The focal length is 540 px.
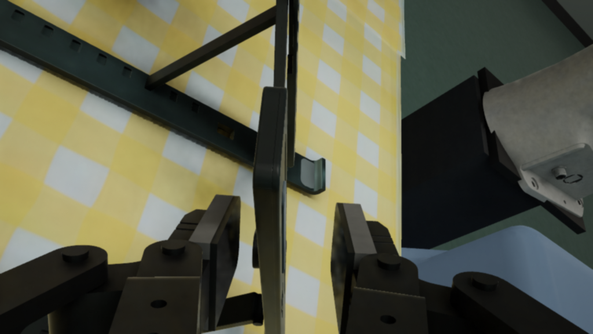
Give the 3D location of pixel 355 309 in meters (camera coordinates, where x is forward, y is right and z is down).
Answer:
(0.085, 0.009, 0.022)

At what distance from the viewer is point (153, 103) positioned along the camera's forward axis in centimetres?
33.9

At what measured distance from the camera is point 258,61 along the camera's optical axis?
0.440 metres

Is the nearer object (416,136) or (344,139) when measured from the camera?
(344,139)

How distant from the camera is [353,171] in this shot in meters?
0.461

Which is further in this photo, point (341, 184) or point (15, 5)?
point (341, 184)

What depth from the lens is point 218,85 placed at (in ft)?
1.299

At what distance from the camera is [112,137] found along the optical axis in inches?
12.50

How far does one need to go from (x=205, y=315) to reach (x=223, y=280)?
0.045 feet

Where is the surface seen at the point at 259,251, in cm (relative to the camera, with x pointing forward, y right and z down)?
(14.0, -1.0, 2.2)

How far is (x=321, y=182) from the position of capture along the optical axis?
40.1cm

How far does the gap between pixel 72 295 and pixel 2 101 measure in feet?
0.731

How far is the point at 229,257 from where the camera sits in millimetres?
140

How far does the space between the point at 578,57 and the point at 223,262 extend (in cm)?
63.5

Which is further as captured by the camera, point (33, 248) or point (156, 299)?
point (33, 248)

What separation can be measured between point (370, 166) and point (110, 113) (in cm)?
23.9

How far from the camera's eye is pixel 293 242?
1.242 feet

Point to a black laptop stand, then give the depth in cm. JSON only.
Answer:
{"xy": [121, 89], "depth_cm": 32.7}
